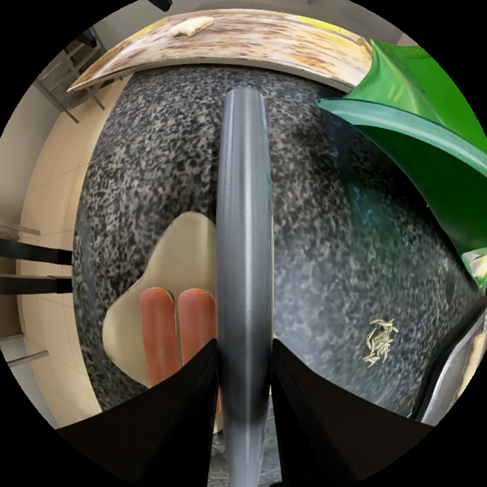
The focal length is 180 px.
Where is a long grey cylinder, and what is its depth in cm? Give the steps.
Location: (243, 151)
Edge pixels: (215, 286), (273, 286)
Size in pixels = 273 - 215 = 58 px
True size ≈ 2.2 cm
Depth = focal length · true size / size in pixels = 180 · 2.2 / 58 = 6.8 cm
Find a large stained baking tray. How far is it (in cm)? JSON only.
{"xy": [281, 42], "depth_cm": 17.2}
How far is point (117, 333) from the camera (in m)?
0.112
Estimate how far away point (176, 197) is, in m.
0.131
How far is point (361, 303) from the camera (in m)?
0.117
